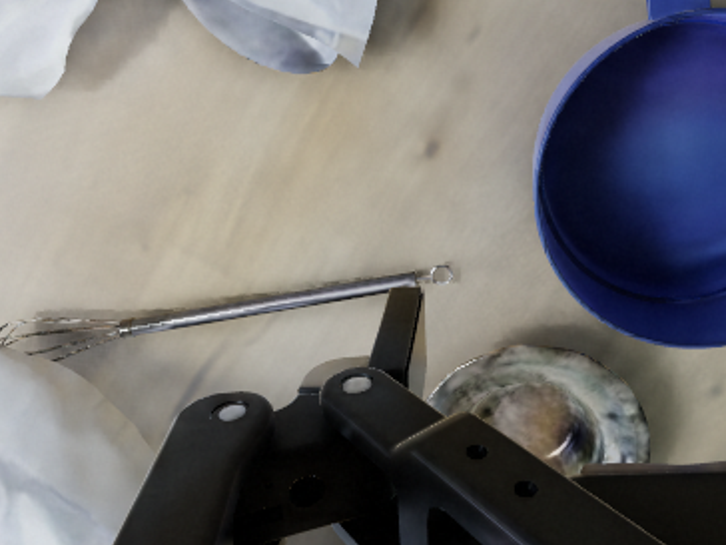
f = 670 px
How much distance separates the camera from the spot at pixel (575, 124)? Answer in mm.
223 mm.
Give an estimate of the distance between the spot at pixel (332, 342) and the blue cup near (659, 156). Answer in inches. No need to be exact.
6 in.
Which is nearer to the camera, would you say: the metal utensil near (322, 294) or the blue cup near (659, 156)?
The blue cup.
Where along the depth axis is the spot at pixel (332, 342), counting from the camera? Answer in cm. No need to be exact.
28 cm.
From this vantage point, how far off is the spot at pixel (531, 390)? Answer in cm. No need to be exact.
27 cm.
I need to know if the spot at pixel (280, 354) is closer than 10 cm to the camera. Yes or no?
No.
